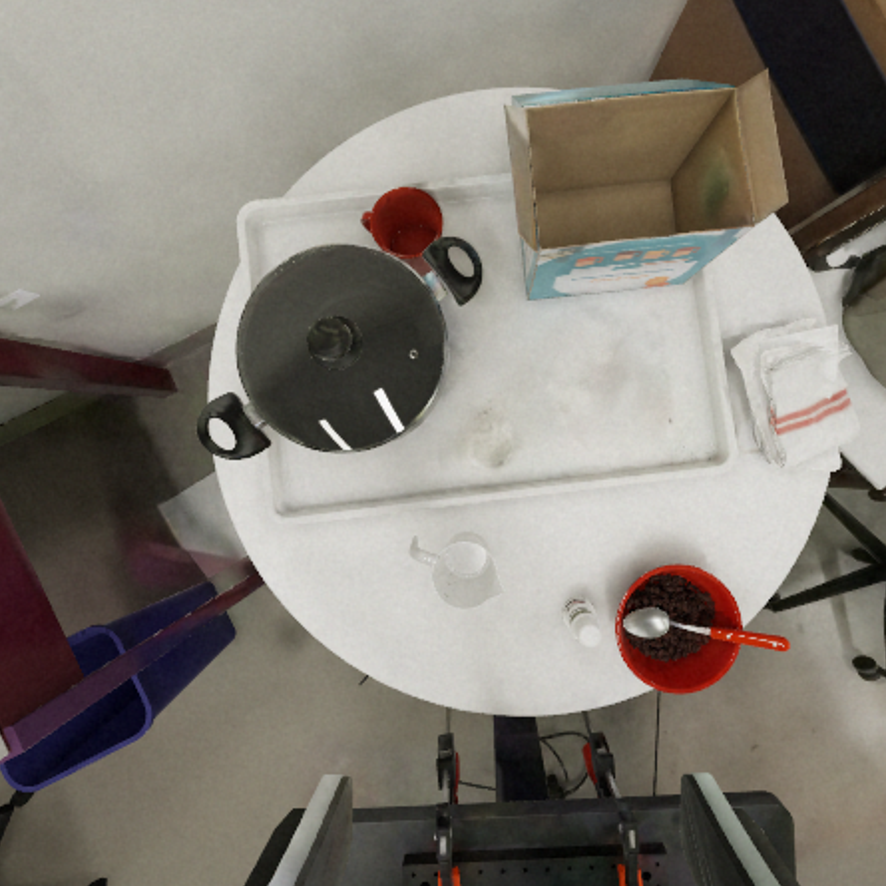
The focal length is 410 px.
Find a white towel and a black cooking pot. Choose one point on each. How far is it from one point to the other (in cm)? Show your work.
White towel: pixel (807, 423), depth ~ 55.2 cm
Black cooking pot: pixel (239, 417), depth ~ 47.7 cm
Difference across the image ~ 71.6 cm
Depth difference = 55.2 - 47.7 = 7.5 cm
Straight-line distance = sqrt(difference across the image**2 + depth difference**2) = sqrt(71.6**2 + 7.5**2) = 72.0 cm
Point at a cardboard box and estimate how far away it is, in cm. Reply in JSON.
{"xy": [576, 208], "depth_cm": 59.8}
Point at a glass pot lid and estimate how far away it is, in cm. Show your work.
Position in the image: (383, 343)
Opposite edges: (234, 348), (447, 348)
Size in pixels = 447 - 234 = 213 px
Actual size ~ 24.5 cm
Depth = focal length * actual size / size in pixels = 410 * 24.5 / 213 = 47.2 cm
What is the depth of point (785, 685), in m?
1.32
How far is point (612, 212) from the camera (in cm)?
59.9
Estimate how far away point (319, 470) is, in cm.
58.2
